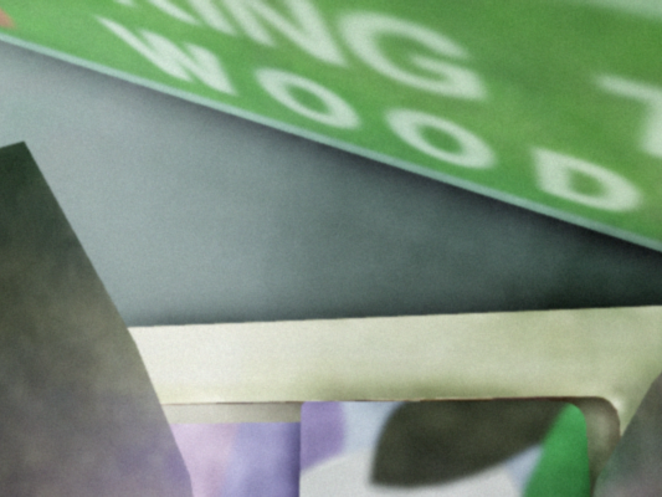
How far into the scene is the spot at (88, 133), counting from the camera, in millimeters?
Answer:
124 millimeters.
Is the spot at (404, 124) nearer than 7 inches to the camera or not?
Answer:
Yep.
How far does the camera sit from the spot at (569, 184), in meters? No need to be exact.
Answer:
0.09 meters.
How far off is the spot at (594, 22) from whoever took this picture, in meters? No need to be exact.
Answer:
0.06 meters.
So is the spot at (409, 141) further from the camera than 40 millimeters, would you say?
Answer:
Yep.
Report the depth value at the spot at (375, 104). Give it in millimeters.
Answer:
89 millimeters.
